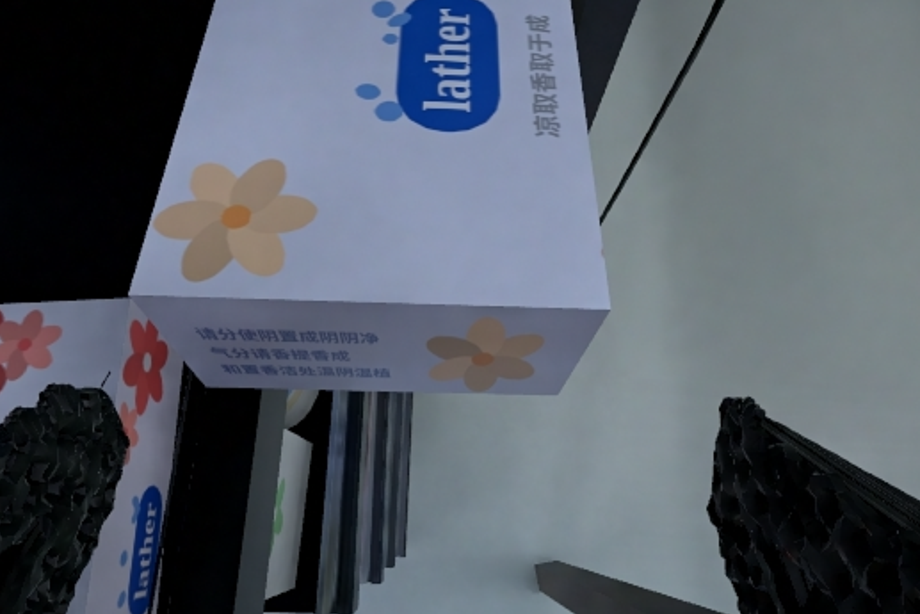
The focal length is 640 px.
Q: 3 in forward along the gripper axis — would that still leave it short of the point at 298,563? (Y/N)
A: Y
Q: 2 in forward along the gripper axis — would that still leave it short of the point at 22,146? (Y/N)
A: Y
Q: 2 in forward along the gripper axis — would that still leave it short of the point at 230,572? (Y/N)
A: N
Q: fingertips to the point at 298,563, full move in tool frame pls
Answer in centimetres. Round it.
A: left by 8 cm, down by 24 cm, forward by 15 cm
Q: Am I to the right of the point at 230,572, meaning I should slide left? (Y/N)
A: Y
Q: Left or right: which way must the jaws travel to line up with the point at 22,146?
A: left
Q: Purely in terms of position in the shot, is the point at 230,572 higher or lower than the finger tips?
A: lower
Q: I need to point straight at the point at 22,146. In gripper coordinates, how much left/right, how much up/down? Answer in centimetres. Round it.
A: left by 12 cm, up by 1 cm
